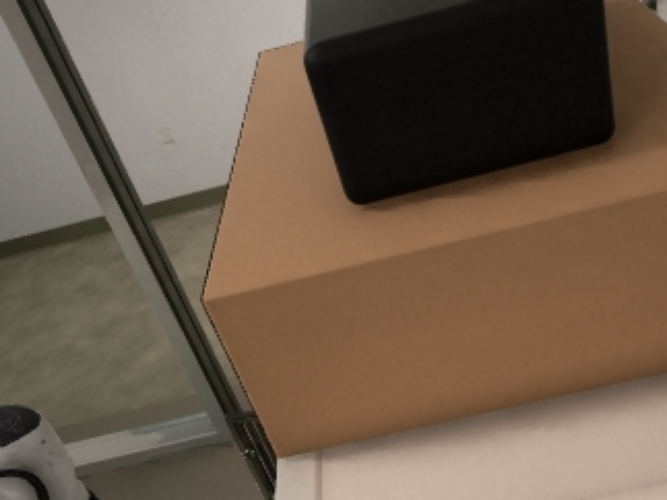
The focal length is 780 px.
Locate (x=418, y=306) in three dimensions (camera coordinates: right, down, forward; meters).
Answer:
(0.035, 0.024, 0.324)

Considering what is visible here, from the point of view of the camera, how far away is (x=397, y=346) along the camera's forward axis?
0.335 m

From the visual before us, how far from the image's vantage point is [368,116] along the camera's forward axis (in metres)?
0.319

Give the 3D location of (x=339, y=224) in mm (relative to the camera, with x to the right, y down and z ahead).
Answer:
(3, -11, 340)

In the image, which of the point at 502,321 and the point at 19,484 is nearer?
the point at 502,321

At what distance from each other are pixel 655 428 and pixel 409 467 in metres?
0.107

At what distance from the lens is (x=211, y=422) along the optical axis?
271.3 centimetres

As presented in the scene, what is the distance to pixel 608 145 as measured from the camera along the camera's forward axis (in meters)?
0.331

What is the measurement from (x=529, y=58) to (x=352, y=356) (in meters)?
0.144

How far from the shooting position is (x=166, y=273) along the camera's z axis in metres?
2.362

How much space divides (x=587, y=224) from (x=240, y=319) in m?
0.145

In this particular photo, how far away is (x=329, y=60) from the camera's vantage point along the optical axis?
0.307 m

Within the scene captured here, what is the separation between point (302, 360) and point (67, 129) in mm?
1883

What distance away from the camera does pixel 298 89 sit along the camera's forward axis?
0.492 metres

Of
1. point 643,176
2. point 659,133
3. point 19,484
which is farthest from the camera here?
point 19,484

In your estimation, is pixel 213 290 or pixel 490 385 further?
pixel 490 385

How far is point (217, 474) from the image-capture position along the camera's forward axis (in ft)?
8.447
